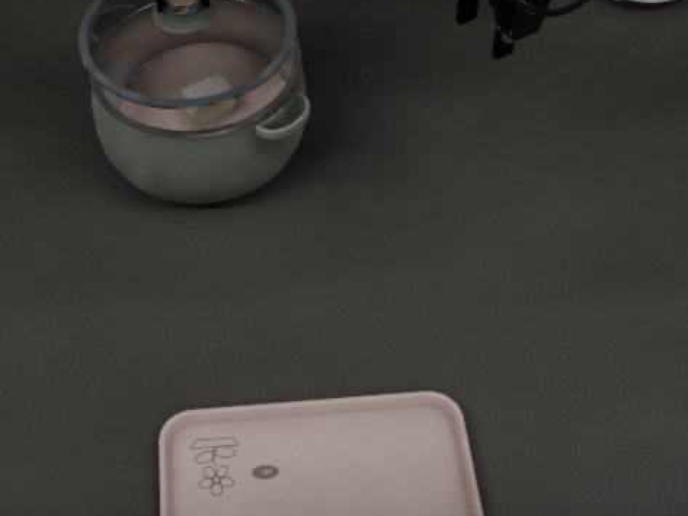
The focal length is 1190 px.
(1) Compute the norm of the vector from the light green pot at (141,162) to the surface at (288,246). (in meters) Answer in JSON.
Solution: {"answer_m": 0.19}
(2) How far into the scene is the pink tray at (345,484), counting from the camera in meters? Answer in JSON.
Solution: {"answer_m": 1.18}
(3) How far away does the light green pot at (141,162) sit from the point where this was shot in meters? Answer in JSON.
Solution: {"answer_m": 1.33}
